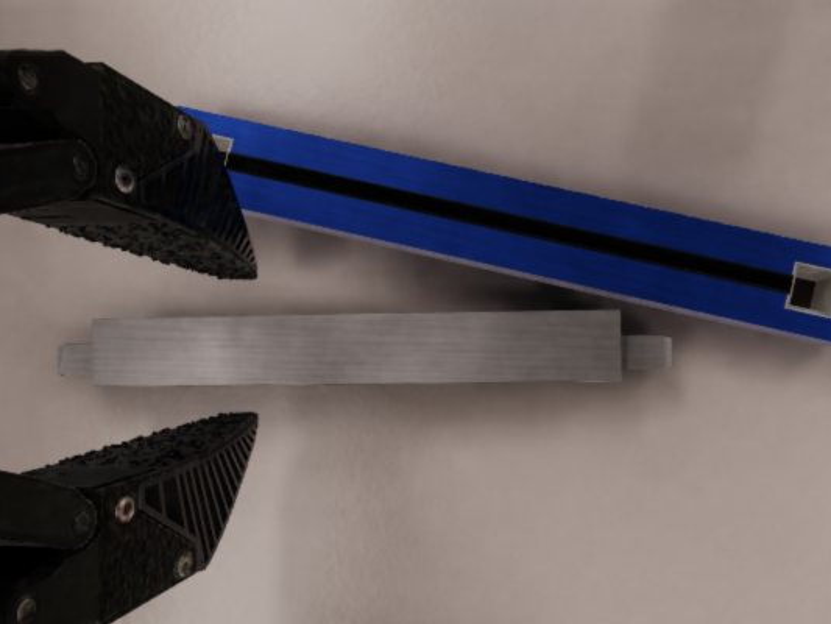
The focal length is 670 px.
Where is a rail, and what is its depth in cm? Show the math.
Position in the image: (644, 267)
Endpoints: (503, 272), (523, 180)
Apparent size = √((523 − 503)² + (272 − 180)²) = 94 px
Physical size ≈ 2.7 cm
Depth = focal length × physical size ÷ apparent size = 670 × 2.7 ÷ 94 = 19.2 cm
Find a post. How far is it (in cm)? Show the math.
Position in the image: (303, 347)
Endpoints: (57, 351), (671, 344)
Apparent size = √((671 − 57)² + (351 − 344)²) = 614 px
Physical size ≈ 18.2 cm
Depth = focal length × physical size ÷ apparent size = 670 × 18.2 ÷ 614 = 19.9 cm
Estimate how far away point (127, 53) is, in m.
0.22
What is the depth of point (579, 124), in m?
0.21
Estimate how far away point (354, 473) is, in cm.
21.0
